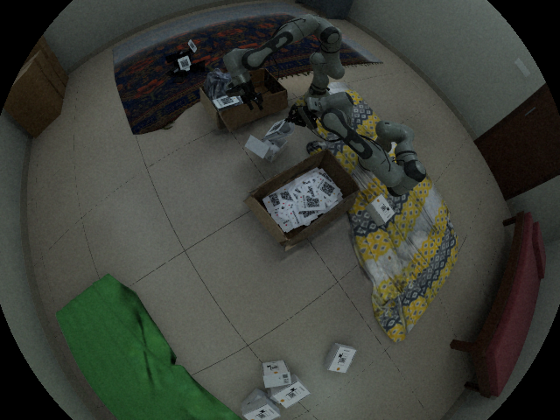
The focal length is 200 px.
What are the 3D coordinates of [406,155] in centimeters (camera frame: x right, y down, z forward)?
(60.8, -26.3, 82.5)

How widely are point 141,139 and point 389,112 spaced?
203.0cm

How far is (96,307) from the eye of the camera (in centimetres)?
75.5

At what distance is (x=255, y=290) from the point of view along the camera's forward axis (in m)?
0.961

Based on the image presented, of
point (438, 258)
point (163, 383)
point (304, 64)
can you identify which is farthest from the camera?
point (304, 64)

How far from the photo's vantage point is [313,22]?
633 millimetres

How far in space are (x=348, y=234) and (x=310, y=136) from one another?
683 mm

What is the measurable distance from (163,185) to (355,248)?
1.169 metres

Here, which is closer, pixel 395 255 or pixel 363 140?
pixel 363 140

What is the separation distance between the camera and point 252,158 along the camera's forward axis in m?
1.171

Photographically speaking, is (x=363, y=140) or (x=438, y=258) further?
(x=438, y=258)

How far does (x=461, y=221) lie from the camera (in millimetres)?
1305

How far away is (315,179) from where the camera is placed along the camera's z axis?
1138 millimetres

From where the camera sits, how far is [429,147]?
4.862 ft

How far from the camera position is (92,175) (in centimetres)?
98.5

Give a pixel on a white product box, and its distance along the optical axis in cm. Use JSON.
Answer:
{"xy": [382, 215], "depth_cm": 109.9}

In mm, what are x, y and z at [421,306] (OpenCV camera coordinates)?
(958, 655, 1037)

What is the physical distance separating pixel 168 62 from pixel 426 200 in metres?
2.547
